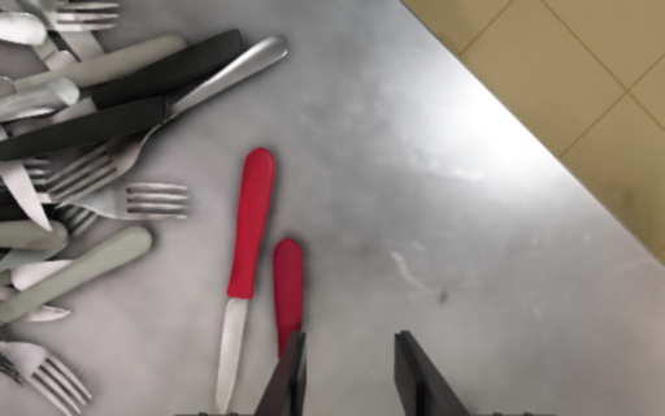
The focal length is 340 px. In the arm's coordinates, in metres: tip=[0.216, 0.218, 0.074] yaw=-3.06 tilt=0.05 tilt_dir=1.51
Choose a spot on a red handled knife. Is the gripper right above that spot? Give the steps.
Red handled knife: pixel (287, 264)
Spot straight below the gripper: (345, 300)
Gap right in the picture ≈ -0.038 m
Gap up in the picture ≈ 0.027 m
Picture right, in the arm's axes = (cos(yaw), sin(yaw)) = (cos(-3.06), sin(-3.06)) = (-0.997, -0.082)
Picture up, in the arm's axes = (-sin(yaw), cos(yaw)) = (0.082, -0.997)
Move = gap right × picture right + gap up × picture up = -0.038 × (-0.997, -0.082) + 0.027 × (0.082, -0.997) = (0.040, -0.024) m
Target = tip + move = (0.216, 0.218) + (0.040, -0.024) = (0.256, 0.194) m
Distance to move = √(0.040² + (-0.024)²) = 0.047 m
Lined up (within 0.02 m)? 0.047 ≥ 0.02, so no
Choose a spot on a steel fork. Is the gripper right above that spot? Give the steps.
Steel fork: pixel (131, 142)
Spot straight below the gripper: (345, 300)
Gap right in the picture ≈ -0.135 m
Gap up in the picture ≈ 0.105 m
Picture right, in the arm's axes = (cos(yaw), sin(yaw)) = (cos(-3.06), sin(-3.06)) = (-0.997, -0.082)
Picture up, in the arm's axes = (-sin(yaw), cos(yaw)) = (0.082, -0.997)
Move = gap right × picture right + gap up × picture up = -0.135 × (-0.997, -0.082) + 0.105 × (0.082, -0.997) = (0.143, -0.094) m
Target = tip + move = (0.216, 0.218) + (0.143, -0.094) = (0.359, 0.124) m
Distance to move = √(0.143² + (-0.094)²) = 0.171 m
Lined up (within 0.02 m)? 0.171 ≥ 0.02, so no
